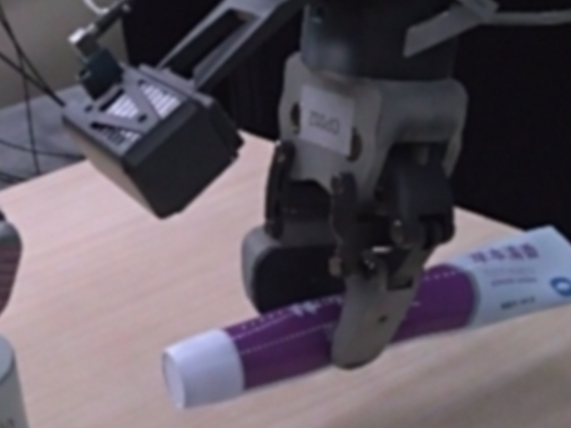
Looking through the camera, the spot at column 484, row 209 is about 180 cm away.
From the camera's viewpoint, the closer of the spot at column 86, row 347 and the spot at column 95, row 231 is the spot at column 86, row 347.
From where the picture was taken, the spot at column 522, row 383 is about 49 cm away.
